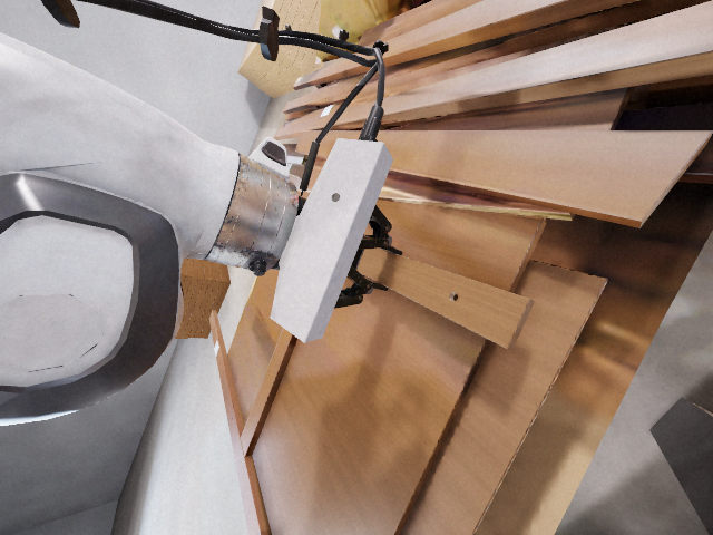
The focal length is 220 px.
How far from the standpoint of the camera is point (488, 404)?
0.232m

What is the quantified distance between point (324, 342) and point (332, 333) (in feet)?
0.092

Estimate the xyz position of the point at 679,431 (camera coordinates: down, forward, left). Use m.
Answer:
(0.337, 0.452, -0.661)

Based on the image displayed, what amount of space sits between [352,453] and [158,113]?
421mm

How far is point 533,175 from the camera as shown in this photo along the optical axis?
0.697 ft

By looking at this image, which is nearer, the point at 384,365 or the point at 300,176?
the point at 384,365

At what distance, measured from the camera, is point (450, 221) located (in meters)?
0.292

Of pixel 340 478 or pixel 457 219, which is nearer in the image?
pixel 457 219

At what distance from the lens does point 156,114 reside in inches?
4.96

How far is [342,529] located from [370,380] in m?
0.198

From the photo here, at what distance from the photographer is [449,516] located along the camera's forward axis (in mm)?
234

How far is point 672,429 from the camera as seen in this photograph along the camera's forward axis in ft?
1.571

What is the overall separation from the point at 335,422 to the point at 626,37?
54.2 centimetres

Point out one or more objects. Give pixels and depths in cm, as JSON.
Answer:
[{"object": "brown wooden plank", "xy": [433, 283], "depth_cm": 25.6}]

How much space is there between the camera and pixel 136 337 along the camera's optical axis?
10.8cm

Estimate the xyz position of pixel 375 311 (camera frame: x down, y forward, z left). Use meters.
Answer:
(0.070, 0.349, -0.031)

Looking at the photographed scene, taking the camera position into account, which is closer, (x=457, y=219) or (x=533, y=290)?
(x=533, y=290)

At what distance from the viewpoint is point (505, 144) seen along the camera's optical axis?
237mm
